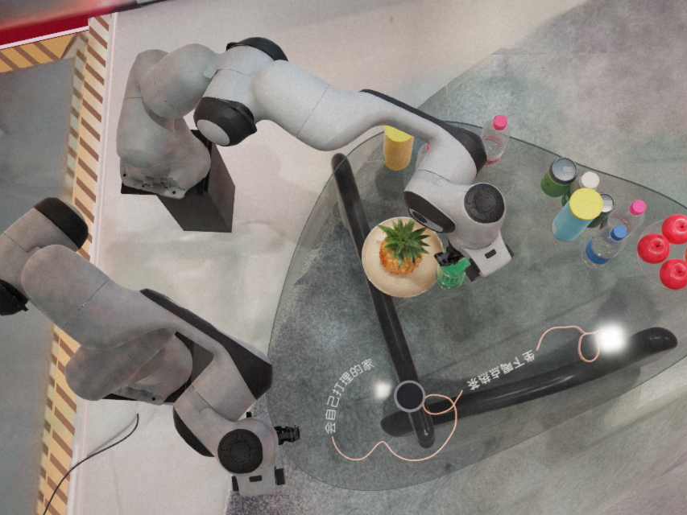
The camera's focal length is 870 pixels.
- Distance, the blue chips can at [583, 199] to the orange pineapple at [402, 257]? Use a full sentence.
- Measured in 3D, the distance from the blue chips can at [583, 199] to the orange pineapple at [402, 257] is 0.41 m.
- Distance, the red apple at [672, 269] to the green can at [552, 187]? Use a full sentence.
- Measured in 3D, the distance from the red apple at [672, 269] to the green can at [552, 187] is 0.32 m.
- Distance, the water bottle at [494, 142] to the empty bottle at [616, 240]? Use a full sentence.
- Measured in 3D, the distance from the water bottle at [494, 142] to the empty bottle at [616, 240] is 0.34 m.
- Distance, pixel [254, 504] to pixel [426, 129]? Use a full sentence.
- Measured in 3D, the distance from pixel [254, 504] to pixel [426, 129] is 1.24 m.
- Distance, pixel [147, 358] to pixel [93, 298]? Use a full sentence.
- Measured in 3D, the distance from pixel [147, 358] to pixel [93, 298] is 0.38 m.
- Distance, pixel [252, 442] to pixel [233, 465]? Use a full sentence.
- Measured in 3D, the distance from pixel [252, 442] to pixel [233, 465] is 0.05 m.
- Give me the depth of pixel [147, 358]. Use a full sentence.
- Pixel [147, 358] sits 1.67 m from the camera.
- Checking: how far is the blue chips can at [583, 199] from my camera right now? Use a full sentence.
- The estimated depth of the blue chips can at [583, 199] from the camera is 1.87 m.
